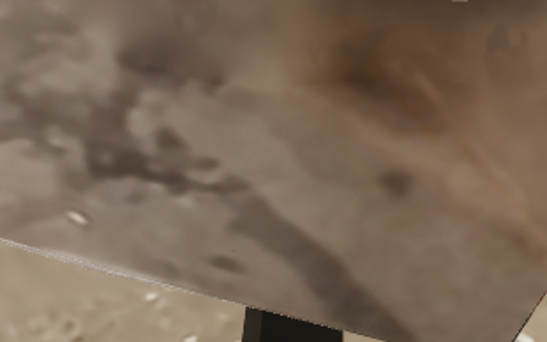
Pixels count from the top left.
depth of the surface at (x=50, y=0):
31.8 centimeters.
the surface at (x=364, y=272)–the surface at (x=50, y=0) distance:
10.3 centimeters.
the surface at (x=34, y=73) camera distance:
32.6 centimeters.
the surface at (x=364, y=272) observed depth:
34.6 centimeters.
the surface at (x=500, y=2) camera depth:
31.3 centimeters.
